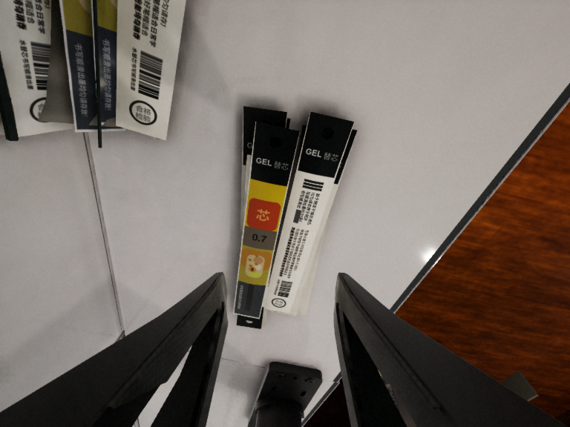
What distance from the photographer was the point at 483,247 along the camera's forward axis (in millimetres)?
1449

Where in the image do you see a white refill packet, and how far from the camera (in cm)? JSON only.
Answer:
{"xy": [304, 224], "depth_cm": 16.2}

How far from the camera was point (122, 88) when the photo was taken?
118 millimetres

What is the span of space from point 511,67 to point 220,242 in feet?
0.707

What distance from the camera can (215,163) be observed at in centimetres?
15.5

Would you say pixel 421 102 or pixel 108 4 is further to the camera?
pixel 421 102

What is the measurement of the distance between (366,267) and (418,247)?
0.145 ft

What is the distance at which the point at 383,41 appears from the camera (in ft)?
0.381

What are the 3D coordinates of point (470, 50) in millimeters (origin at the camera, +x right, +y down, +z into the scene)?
(97, -85, 116)

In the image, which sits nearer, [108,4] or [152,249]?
[108,4]

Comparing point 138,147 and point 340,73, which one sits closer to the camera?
point 340,73

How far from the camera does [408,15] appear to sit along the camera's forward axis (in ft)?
0.362

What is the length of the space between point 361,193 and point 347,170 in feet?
0.068

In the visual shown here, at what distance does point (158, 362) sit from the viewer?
47 mm

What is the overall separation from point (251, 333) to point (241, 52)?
0.261 m

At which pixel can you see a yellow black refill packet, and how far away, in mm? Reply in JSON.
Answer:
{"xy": [268, 193], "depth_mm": 147}

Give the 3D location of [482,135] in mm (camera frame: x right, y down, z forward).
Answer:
(120, -48, 135)

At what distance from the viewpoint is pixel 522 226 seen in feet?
4.456

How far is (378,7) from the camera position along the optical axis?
0.110m
